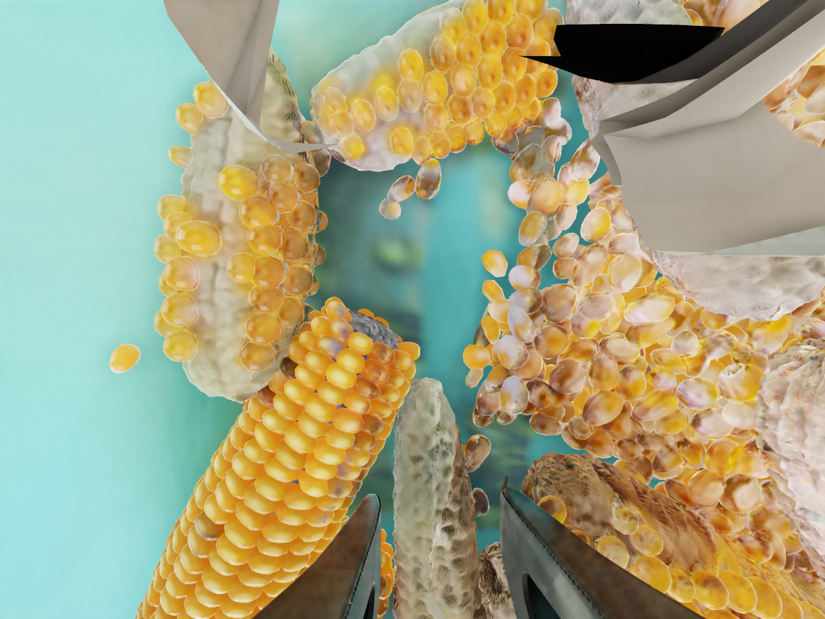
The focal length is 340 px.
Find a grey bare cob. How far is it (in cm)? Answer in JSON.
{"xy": [427, 557], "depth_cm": 9.4}
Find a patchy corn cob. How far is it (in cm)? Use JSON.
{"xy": [219, 293], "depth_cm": 7.4}
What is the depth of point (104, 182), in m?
0.078
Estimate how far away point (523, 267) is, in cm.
9.1
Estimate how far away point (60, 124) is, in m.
0.066
